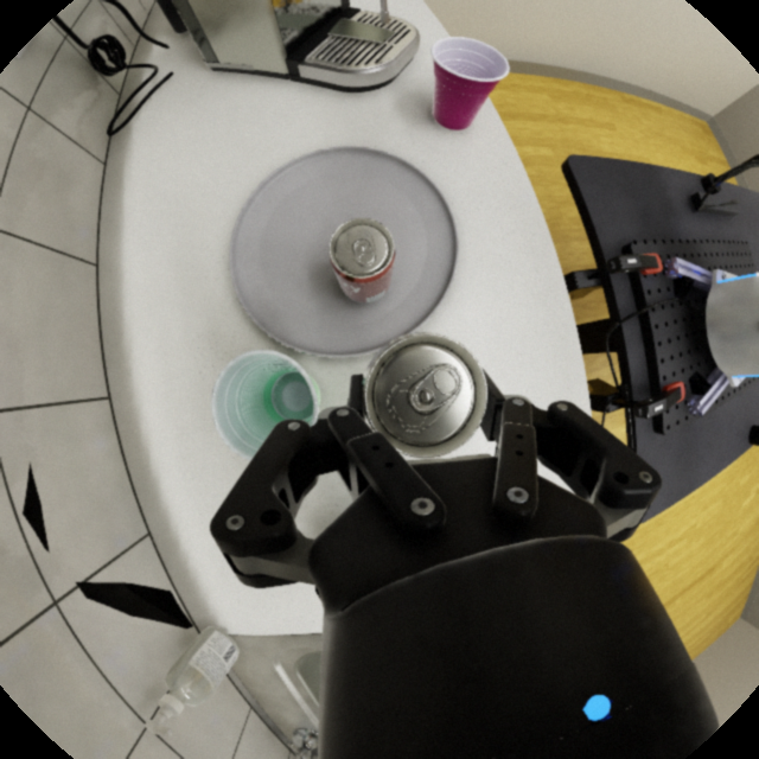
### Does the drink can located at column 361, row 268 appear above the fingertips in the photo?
Yes.

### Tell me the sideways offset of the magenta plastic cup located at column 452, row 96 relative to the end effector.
Around 7.6 cm right.

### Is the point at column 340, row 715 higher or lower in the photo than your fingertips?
The point at column 340, row 715 is lower in the photo.

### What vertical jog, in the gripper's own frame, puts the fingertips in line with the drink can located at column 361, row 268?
It's 4.5 cm up in the gripper's frame.

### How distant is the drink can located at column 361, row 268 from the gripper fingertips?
Distance is 12.8 cm.

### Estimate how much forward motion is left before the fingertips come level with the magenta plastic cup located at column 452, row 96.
Roughly 24.4 cm.

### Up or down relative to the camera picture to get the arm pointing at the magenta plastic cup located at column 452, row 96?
I'd say up.

